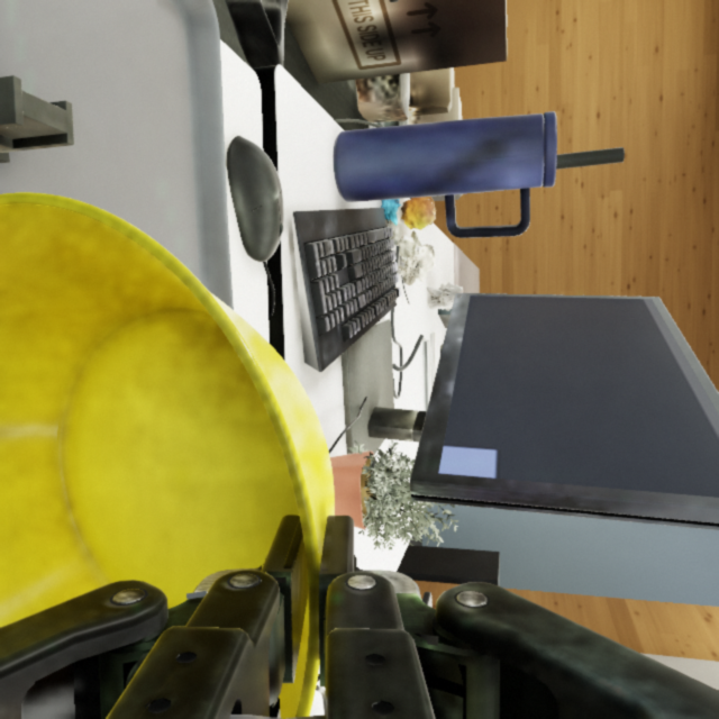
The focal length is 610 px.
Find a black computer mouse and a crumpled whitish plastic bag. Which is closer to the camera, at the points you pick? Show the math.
Black computer mouse: at (257, 176), depth ≈ 52.1 cm
Crumpled whitish plastic bag: at (410, 249), depth ≈ 122.5 cm
Comparison: 52.1 < 122.5
Closer: black computer mouse
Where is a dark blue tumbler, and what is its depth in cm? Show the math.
Location: (446, 152)
Opposite edges: (337, 189), (543, 173)
Size in the image = √((543 − 337)² + (189 − 173)²) = 207 px
Physical size ≈ 25.7 cm
Distance from the camera = focal length × physical size / size in the image = 610 × 25.7 / 207 = 75.7 cm
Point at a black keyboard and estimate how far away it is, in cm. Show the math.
Location: (344, 248)
Opposite edges: (342, 209), (353, 343)
Size in the image = √((353 − 342)² + (343 − 209)²) = 134 px
Physical size ≈ 17.2 cm
Distance from the camera = focal length × physical size / size in the image = 610 × 17.2 / 134 = 78.3 cm
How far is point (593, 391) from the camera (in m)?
0.765
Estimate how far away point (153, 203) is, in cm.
40.7
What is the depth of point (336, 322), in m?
0.684
